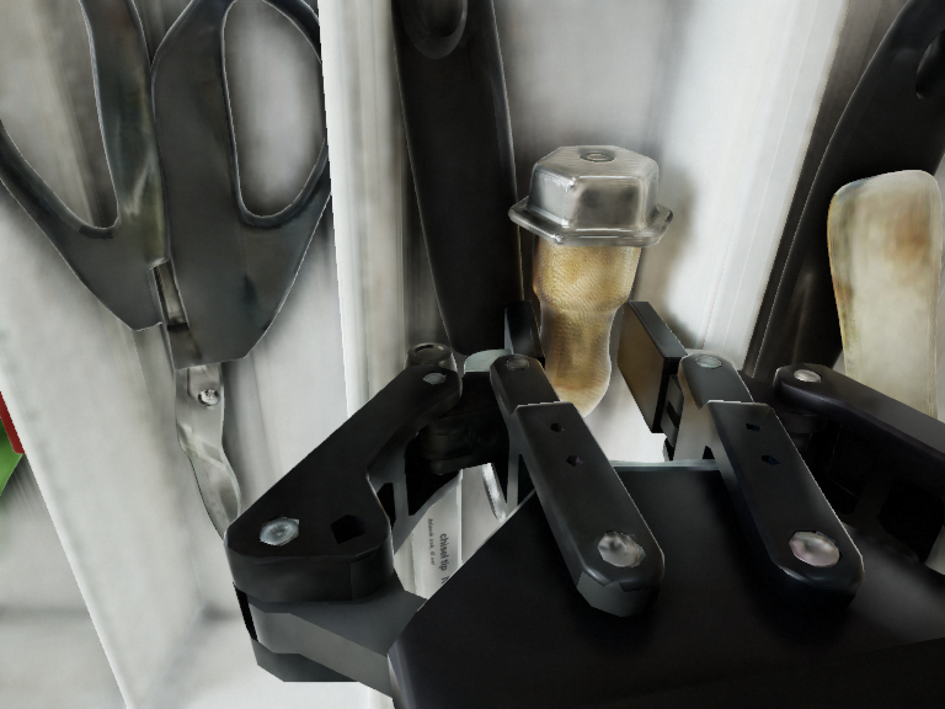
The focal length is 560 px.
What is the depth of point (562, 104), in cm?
16.0
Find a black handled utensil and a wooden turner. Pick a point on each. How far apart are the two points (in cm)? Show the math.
Black handled utensil: pixel (448, 186), depth ≈ 15.1 cm
Wooden turner: pixel (901, 312), depth ≈ 15.3 cm
Gap in the image plane ≈ 12.7 cm
Depth gap = 15.3 - 15.1 = 0.2 cm
Distance = sqrt(gap in the image plane^2 + depth gap^2) = sqrt(12.7^2 + 0.2^2) = 12.7 cm
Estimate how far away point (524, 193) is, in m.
0.171
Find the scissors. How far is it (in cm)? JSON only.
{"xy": [158, 113], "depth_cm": 13.7}
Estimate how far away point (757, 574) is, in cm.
7.6
